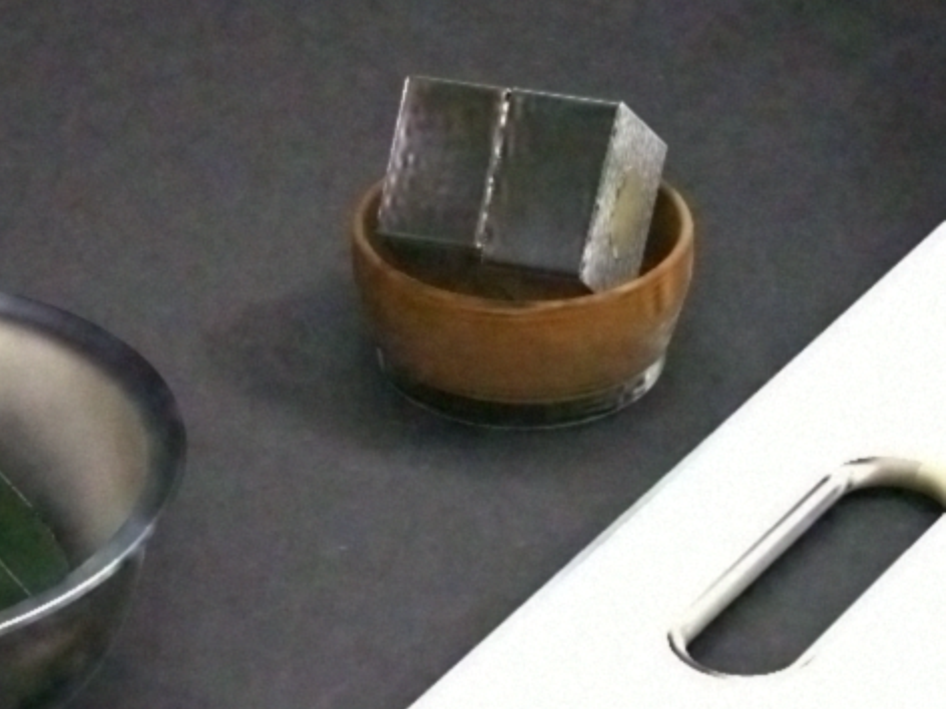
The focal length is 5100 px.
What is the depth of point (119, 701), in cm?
89.8
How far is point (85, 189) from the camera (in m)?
1.062
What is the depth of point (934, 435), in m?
0.955
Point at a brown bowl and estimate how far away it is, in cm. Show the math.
Position in the image: (433, 371)
Edges: (361, 301), (683, 304)
Span in pixels = √((683 − 361)² + (304 − 301)²) = 322 px
Physical span ≈ 6.1 cm
Distance = focal length × physical span ÷ span in pixels = 5100 × 6.1 ÷ 322 = 96.6 cm
